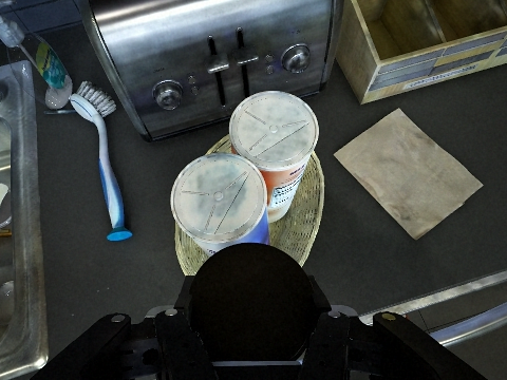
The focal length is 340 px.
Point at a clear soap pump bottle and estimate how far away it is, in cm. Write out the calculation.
Position in the image: (55, 83)
Endpoints: (20, 43), (63, 107)
Apparent size = √((63 − 20)² + (107 − 43)²) = 77 px
Actual size ≈ 11.1 cm
Depth = focal length × actual size ÷ apparent size = 340 × 11.1 ÷ 77 = 49.0 cm
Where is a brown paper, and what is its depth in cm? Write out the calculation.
Position in the image: (415, 164)
Endpoints: (368, 128), (450, 214)
Apparent size = √((450 − 368)² + (214 − 128)²) = 119 px
Actual size ≈ 15.7 cm
Depth = focal length × actual size ÷ apparent size = 340 × 15.7 ÷ 119 = 44.9 cm
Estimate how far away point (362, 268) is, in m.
0.426
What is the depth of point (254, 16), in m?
0.380
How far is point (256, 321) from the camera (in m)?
0.149
